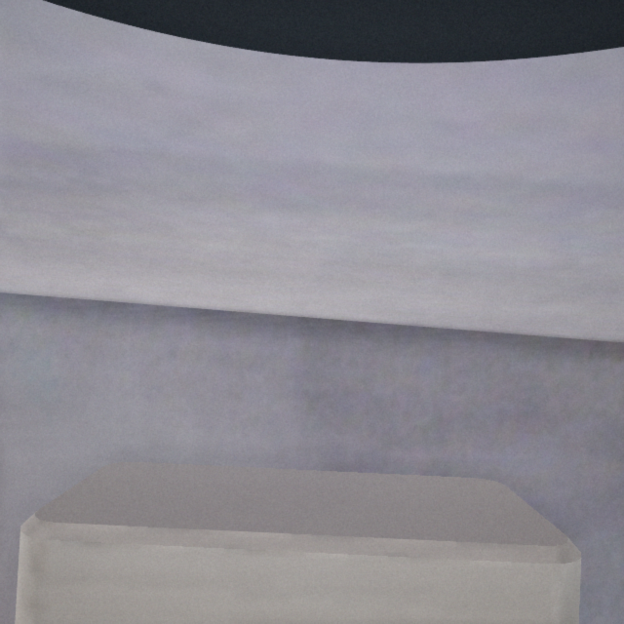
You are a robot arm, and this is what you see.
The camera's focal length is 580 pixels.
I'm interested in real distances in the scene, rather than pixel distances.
Input: Judging from the image, how far is pixel column 269, row 284 from pixel column 503, row 417? No need to be exact.
Output: 0.07 metres
Input: Judging from the image, how far is pixel column 30, row 450 from pixel column 466, row 406? No need to be exact.
Output: 0.09 metres
Input: Judging from the image, how far is pixel column 150, row 374 from pixel column 253, row 489? No need to be exact.
Output: 0.06 metres
Input: Pixel column 269, row 284 closer than 0.03 metres to the lens? Write 1 for yes and 0 for no.
Output: 0
Input: Nearer to camera: pixel column 162, row 342, or pixel column 253, row 489?
Output: Pixel column 253, row 489
Input: Give me the range from the camera to pixel column 503, row 417. No need to be exact.
Output: 0.12 metres
Input: At what distance from the camera does pixel column 150, row 374 appear? No need to be exact.
Output: 0.12 metres
Input: Where along the depth axis is pixel column 466, row 406, counting from the camera? No need to be exact.
Output: 0.12 metres
